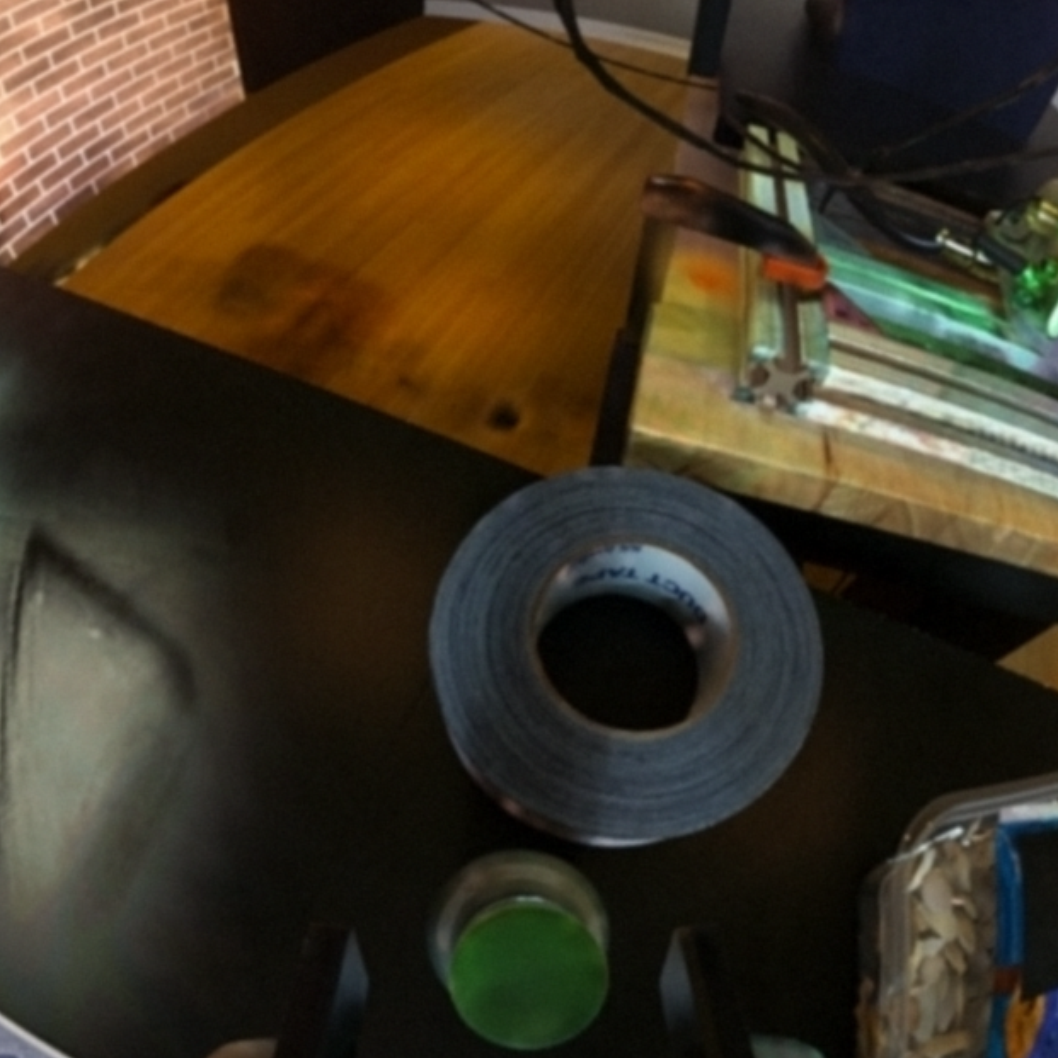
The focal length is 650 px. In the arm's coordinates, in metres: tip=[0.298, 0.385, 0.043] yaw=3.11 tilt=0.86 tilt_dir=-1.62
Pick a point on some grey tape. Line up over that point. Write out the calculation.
Grey tape: at (474, 612)
Where the gripper would land: (512, 936)
Gap right in the picture ≈ -0.012 m
Gap up in the picture ≈ 0.110 m
Picture right, in the arm's axes = (cos(yaw), sin(yaw)) = (cos(3.11), sin(3.11)) = (-1.000, 0.032)
Picture up, in the arm's axes = (-sin(yaw), cos(yaw)) = (-0.032, -1.000)
Move = gap right × picture right + gap up × picture up = -0.012 × (-1.000, 0.032) + 0.110 × (-0.032, -1.000) = (0.008, -0.110) m
Goal = tip + move = (0.298, 0.385) + (0.008, -0.110) = (0.306, 0.275) m
Length of the move = √(0.008² + (-0.110)²) = 0.110 m
Lined up before the move (within 0.02 m)? 0.110 ≥ 0.02, so no
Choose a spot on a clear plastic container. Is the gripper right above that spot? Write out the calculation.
Clear plastic container: at (866, 977)
Where the gripper would land: (512, 936)
Gap right in the picture ≈ 0.149 m
Gap up in the picture ≈ -0.049 m
Picture right, in the arm's axes = (cos(yaw), sin(yaw)) = (cos(3.11), sin(3.11)) = (-1.000, 0.032)
Picture up, in the arm's axes = (-sin(yaw), cos(yaw)) = (-0.032, -1.000)
Move = gap right × picture right + gap up × picture up = 0.149 × (-1.000, 0.032) + (-0.049) × (-0.032, -1.000) = (-0.147, 0.054) m
Goal = tip + move = (0.298, 0.385) + (-0.147, 0.054) = (0.151, 0.439) m
Length of the move = √((-0.147)² + 0.054²) = 0.157 m
Lined up (within 0.02 m)? 0.157 ≥ 0.02, so no
